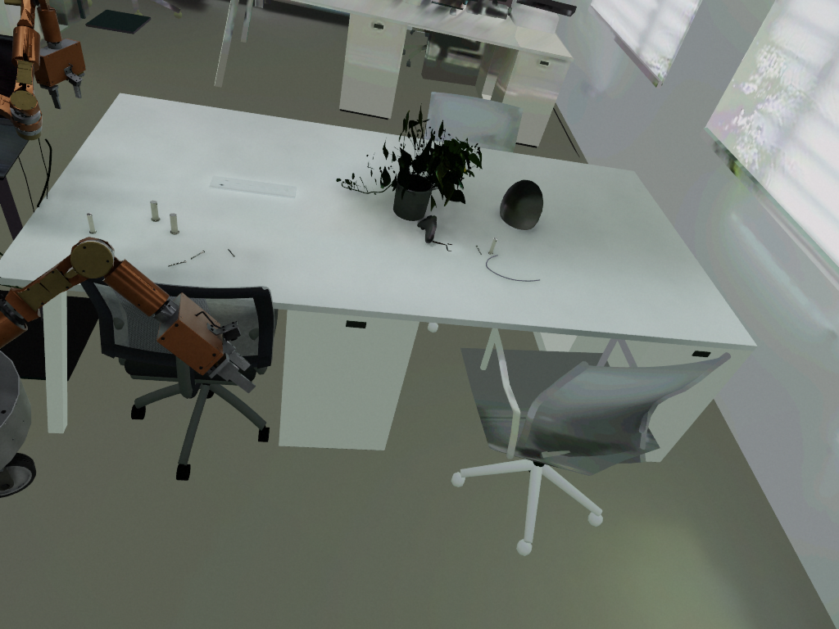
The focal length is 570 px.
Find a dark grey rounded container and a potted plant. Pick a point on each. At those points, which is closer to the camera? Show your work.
Dark grey rounded container: at (525, 205), depth: about 212.8 cm
Potted plant: at (405, 185), depth: about 192.0 cm
Comparison: 192.0 < 212.8
Closer to the camera: potted plant
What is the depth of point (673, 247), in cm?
232.8
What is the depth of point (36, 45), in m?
1.480
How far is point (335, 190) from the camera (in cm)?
213.5
